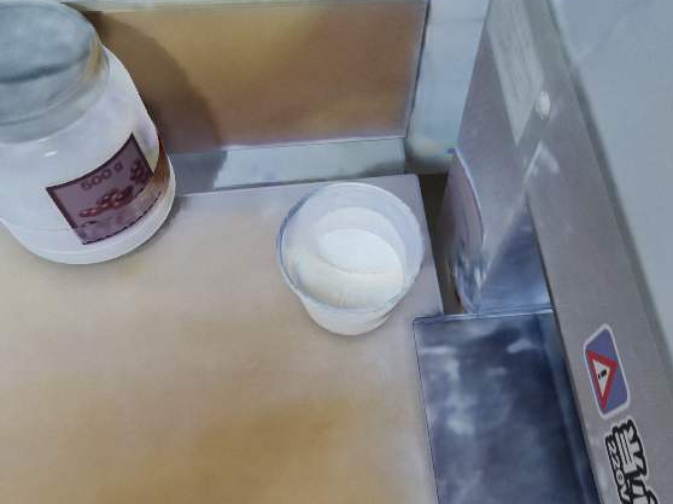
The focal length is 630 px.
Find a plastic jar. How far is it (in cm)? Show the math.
Position in the image: (78, 215)
Edge pixels: (21, 243), (150, 118)
Size in pixels = √((150 − 21)² + (243 − 118)²) = 180 px
Real size ≈ 14.4 cm
Depth = focal length × real size ÷ size in pixels = 630 × 14.4 ÷ 180 = 50.4 cm
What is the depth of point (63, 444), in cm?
47.7
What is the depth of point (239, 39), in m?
0.510
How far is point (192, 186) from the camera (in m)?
0.619
